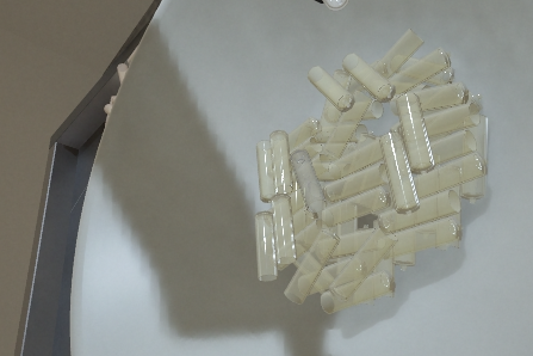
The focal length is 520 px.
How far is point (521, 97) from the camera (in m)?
0.278
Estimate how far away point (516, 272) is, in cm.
22.1
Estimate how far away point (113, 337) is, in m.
0.367
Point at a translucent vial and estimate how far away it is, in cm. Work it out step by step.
Location: (302, 155)
Opposite edges: (297, 149), (319, 212)
Size in pixels = √((319 − 297)² + (212 − 149)²) = 67 px
True size ≈ 4.9 cm
Distance from the camera = focal length × true size ÷ size in pixels = 520 × 4.9 ÷ 67 = 38.0 cm
